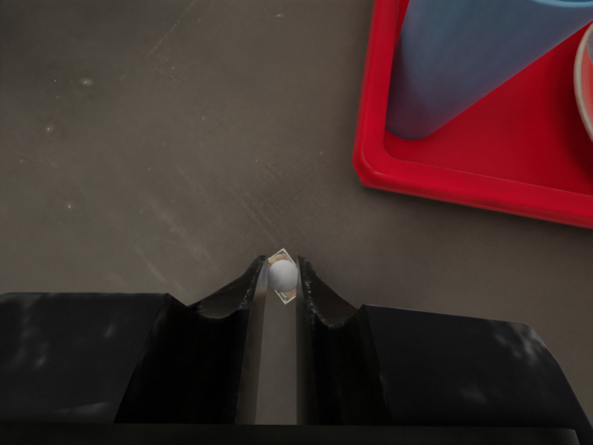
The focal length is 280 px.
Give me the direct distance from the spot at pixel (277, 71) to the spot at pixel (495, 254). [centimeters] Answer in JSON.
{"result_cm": 23.7}

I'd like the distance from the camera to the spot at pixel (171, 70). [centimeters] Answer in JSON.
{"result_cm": 24.3}

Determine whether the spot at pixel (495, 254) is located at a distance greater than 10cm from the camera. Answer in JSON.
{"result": true}

